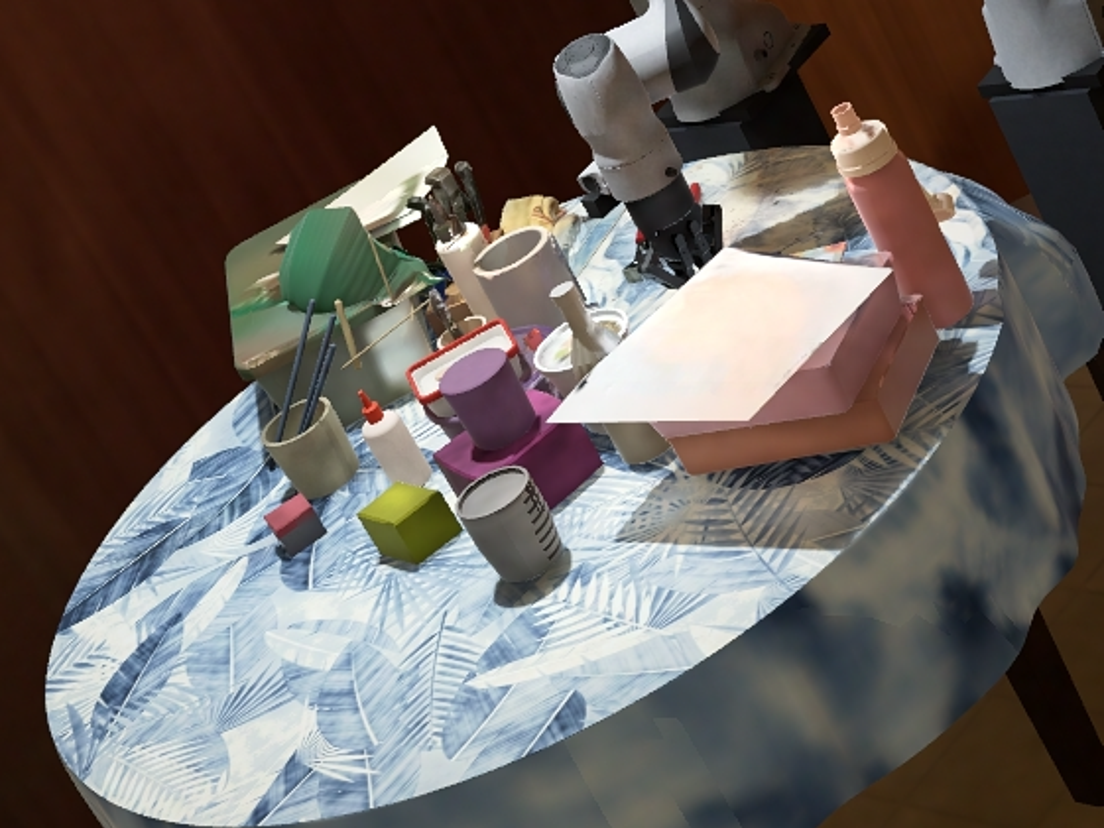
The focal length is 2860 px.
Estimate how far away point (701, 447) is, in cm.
302.3
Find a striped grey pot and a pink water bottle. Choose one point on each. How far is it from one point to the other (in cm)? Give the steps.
Striped grey pot: pixel (500, 510), depth ≈ 299.3 cm
Pink water bottle: pixel (890, 191), depth ≈ 297.0 cm
Gap across the image ≈ 52.3 cm
Depth gap = 299.3 - 297.0 = 2.3 cm
Distance = √(gap across the image² + depth gap²) = √(52.3² + 2.3²) = 52.4 cm
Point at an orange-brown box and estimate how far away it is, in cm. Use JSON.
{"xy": [719, 451], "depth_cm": 301.7}
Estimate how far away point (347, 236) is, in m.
3.455
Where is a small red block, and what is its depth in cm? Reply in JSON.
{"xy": [286, 522], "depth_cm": 335.0}
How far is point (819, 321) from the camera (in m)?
2.894
